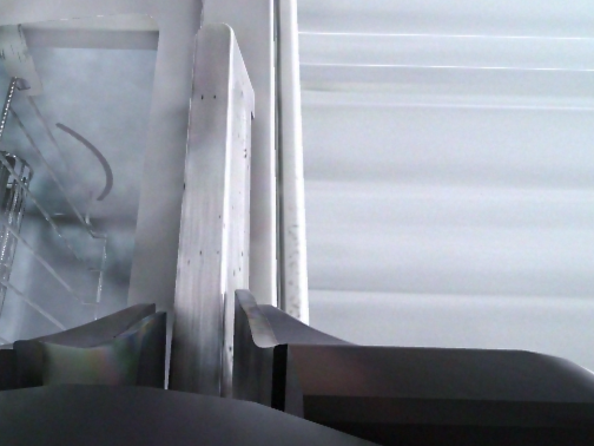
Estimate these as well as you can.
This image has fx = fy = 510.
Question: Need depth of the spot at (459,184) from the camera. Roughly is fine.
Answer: 70 centimetres

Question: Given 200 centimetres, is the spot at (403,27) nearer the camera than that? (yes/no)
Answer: yes

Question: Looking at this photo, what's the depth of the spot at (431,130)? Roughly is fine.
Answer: 71 centimetres

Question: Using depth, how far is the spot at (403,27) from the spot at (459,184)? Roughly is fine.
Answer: 28 centimetres

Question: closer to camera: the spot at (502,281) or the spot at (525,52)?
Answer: the spot at (502,281)

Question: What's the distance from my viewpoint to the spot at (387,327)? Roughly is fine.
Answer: 57 centimetres

